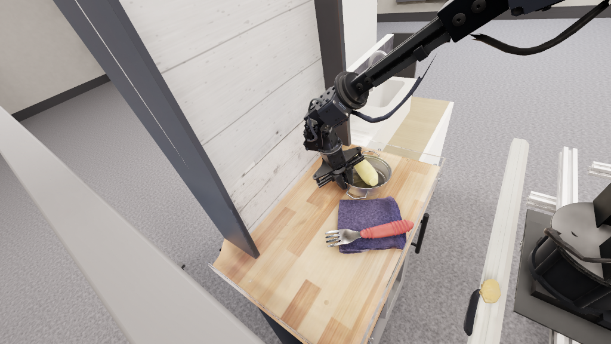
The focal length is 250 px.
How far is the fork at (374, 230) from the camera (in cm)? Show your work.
True size ≈ 12.9 cm
Edges: (334, 238), (414, 224)
Apparent size = √((414 - 334)² + (238 - 224)²) = 81 px
Distance = focal length · true size / apparent size = 250 · 12.9 / 81 = 39.8 cm
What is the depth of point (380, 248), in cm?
39.7
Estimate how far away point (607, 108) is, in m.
1.392
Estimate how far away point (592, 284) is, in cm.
25.8
